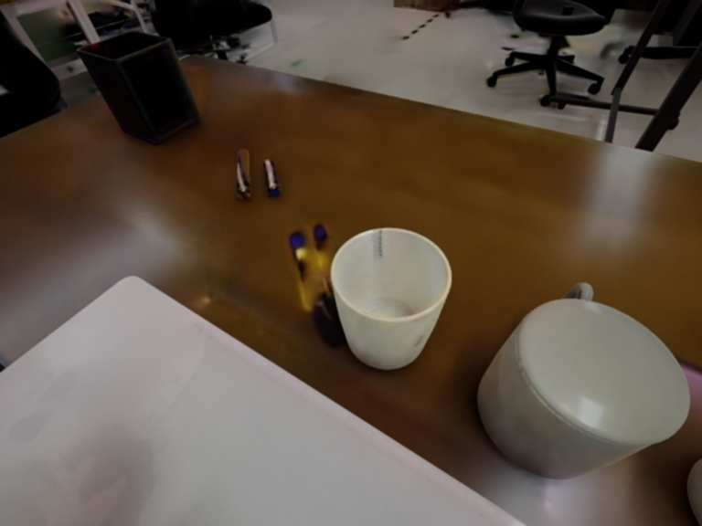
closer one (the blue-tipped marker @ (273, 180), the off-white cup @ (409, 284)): off-white cup
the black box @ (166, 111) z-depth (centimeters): 51.8
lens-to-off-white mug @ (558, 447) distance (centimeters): 18.7
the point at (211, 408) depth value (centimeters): 23.8
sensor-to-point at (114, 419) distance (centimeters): 23.5
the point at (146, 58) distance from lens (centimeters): 46.7
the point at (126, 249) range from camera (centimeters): 38.4
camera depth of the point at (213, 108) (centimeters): 60.4
